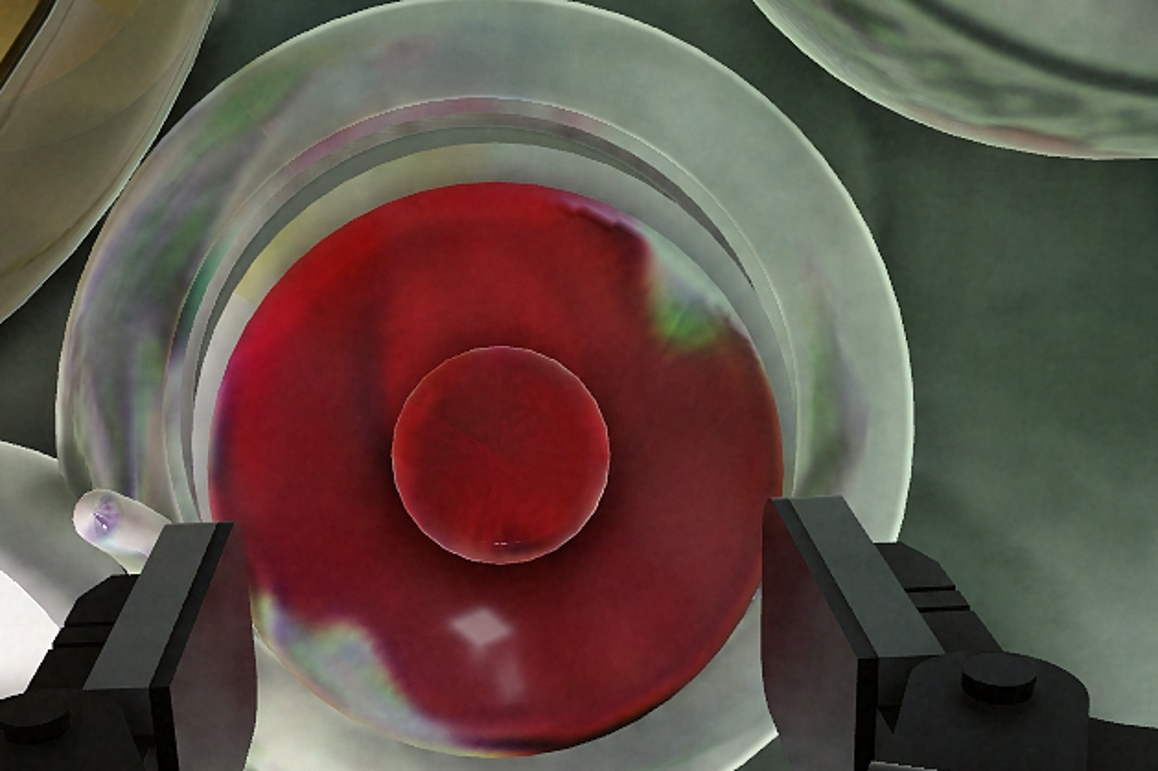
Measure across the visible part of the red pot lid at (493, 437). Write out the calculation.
Actual span: about 8.1 cm
Edges: (365, 171), (631, 722)
Span in the image = sqrt((631 - 365)^2 + (722 - 171)^2) = 612 px
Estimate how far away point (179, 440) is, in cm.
22.0
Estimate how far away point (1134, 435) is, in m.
0.297
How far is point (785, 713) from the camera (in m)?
0.151
